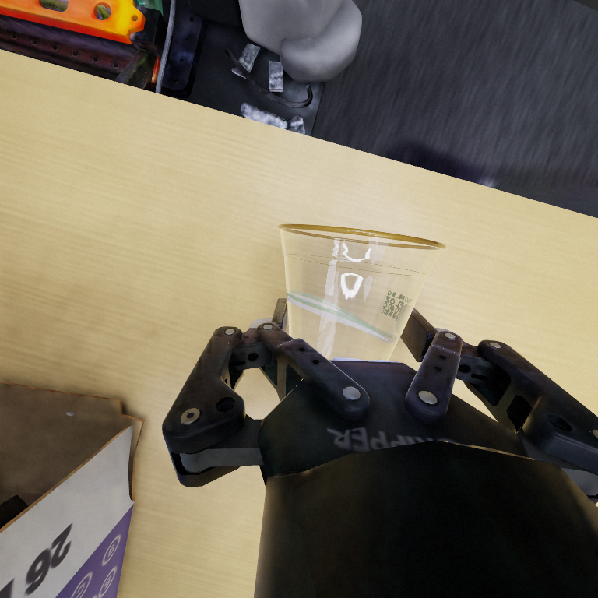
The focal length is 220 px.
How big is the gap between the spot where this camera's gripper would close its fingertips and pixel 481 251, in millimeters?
121

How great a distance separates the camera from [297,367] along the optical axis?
8.8 centimetres

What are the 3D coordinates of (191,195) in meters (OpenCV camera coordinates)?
(-0.085, -0.082, 0.177)

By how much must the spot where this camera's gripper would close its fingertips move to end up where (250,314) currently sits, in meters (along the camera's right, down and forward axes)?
(-0.071, 0.007, 0.007)

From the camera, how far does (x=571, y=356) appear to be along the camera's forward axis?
0.599 ft

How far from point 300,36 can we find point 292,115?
0.07 m

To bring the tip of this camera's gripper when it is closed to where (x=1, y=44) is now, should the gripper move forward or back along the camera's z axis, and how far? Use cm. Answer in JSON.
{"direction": "forward", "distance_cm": 10.7}

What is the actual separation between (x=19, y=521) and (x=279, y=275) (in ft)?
0.60

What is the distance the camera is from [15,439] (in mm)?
177

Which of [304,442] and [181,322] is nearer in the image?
[304,442]

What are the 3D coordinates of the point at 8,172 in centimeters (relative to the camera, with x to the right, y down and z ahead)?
(-22.7, -9.9, 17.6)

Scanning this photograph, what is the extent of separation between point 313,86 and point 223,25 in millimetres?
138

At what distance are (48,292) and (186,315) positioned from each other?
111mm

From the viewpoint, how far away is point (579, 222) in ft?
0.58

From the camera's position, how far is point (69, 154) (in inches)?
6.89

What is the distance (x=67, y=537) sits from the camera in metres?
0.13

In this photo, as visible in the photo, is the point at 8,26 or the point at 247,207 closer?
the point at 247,207

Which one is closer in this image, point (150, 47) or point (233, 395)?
point (233, 395)

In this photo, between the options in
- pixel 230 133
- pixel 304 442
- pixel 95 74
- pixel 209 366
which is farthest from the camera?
pixel 95 74

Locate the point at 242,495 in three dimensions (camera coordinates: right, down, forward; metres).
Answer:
(-0.047, 0.164, 0.188)

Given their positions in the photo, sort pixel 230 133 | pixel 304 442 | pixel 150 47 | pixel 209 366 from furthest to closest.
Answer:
pixel 150 47
pixel 230 133
pixel 209 366
pixel 304 442

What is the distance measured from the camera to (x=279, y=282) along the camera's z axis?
18.0 centimetres

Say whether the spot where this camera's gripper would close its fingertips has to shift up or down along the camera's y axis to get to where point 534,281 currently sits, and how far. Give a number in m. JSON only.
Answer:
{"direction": "up", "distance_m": 0.019}

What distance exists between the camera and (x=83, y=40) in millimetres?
262

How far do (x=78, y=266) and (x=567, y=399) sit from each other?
29.6 centimetres

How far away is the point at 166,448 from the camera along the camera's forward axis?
18.6 cm

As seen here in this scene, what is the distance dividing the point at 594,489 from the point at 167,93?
1.522 feet
